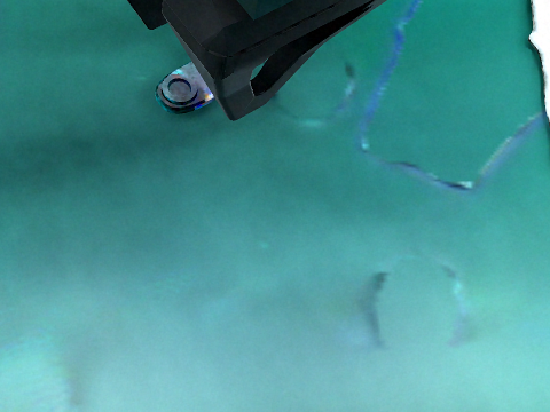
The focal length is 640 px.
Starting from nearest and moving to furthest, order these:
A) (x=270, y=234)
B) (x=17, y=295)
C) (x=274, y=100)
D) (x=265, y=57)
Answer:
(x=265, y=57) < (x=17, y=295) < (x=270, y=234) < (x=274, y=100)

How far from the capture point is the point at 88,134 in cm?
21.4

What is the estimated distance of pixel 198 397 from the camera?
0.613ft

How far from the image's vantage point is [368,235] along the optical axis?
0.22 m

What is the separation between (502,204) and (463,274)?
0.03m

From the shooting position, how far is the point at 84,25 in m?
0.23

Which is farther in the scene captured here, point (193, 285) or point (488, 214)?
point (488, 214)

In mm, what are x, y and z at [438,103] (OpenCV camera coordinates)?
(61, -38, 242)

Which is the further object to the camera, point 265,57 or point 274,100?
point 274,100

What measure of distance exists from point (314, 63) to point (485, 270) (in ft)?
0.32

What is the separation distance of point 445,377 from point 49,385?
118 mm

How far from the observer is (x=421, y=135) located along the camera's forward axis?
235mm

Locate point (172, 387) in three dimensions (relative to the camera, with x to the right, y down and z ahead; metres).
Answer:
(-0.030, 0.053, 0.187)

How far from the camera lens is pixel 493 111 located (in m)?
0.24

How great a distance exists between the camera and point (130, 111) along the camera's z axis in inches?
8.66

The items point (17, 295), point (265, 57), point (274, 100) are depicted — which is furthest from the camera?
point (274, 100)

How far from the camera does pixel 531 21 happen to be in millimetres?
266

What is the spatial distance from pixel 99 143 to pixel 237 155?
1.82 inches

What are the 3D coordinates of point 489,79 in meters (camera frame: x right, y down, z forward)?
(0.083, -0.049, 0.250)

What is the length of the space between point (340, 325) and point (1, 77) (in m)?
0.14

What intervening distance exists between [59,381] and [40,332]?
15 millimetres

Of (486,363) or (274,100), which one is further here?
(274,100)

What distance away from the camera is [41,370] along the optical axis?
0.600ft
